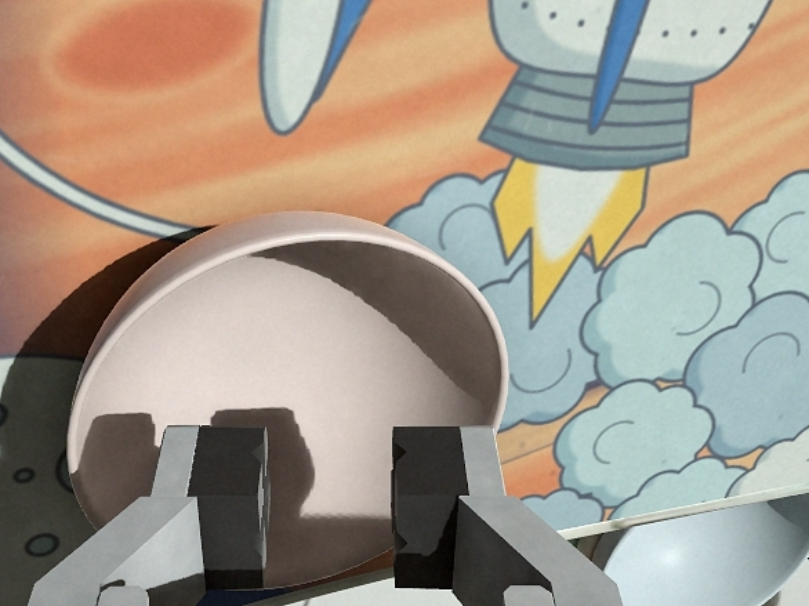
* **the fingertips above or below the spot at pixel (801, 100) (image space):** below
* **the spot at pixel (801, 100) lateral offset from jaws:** right 0.094m
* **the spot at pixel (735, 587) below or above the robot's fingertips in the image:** below
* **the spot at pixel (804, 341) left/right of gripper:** right
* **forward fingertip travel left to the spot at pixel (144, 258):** 0.043m
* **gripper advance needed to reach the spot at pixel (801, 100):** 0.080m
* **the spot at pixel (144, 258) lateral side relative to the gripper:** left
